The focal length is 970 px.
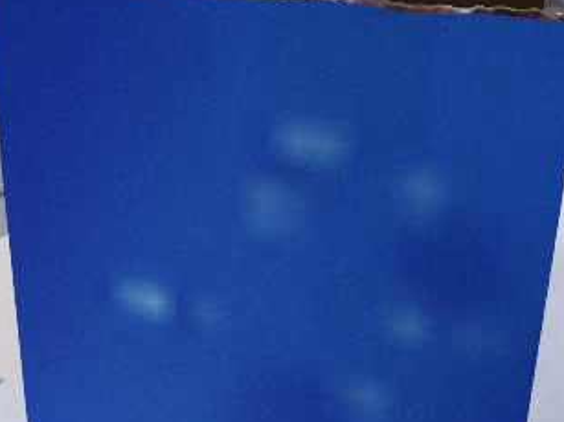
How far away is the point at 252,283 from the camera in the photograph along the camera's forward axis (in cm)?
17.1

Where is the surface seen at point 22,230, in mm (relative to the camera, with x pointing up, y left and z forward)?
(-4, 49, 182)

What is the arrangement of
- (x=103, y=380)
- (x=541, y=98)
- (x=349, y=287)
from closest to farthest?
(x=541, y=98), (x=349, y=287), (x=103, y=380)

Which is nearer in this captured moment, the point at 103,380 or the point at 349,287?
the point at 349,287

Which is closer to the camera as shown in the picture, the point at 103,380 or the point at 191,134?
the point at 191,134

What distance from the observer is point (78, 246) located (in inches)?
7.07

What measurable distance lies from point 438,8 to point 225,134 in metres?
0.040

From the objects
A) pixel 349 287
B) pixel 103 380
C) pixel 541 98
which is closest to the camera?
pixel 541 98

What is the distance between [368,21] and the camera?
14.4cm

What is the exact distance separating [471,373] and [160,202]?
6.0 centimetres

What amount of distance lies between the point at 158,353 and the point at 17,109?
0.053m

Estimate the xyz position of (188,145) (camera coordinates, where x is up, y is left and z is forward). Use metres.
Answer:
(0.011, 0.016, 0.162)

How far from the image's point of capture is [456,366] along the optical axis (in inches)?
6.58

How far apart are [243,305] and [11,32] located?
0.204ft

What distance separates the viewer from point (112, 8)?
155mm

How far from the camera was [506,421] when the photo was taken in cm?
16.9

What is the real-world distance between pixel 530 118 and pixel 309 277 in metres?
0.046

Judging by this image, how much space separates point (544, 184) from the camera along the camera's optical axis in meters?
0.149

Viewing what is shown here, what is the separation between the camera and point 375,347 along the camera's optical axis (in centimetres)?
17.0

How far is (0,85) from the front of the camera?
169 millimetres

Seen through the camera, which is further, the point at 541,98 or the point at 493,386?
the point at 493,386

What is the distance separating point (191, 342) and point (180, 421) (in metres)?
0.020

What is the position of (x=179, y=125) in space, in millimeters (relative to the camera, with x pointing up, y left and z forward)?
(14, 17, 161)
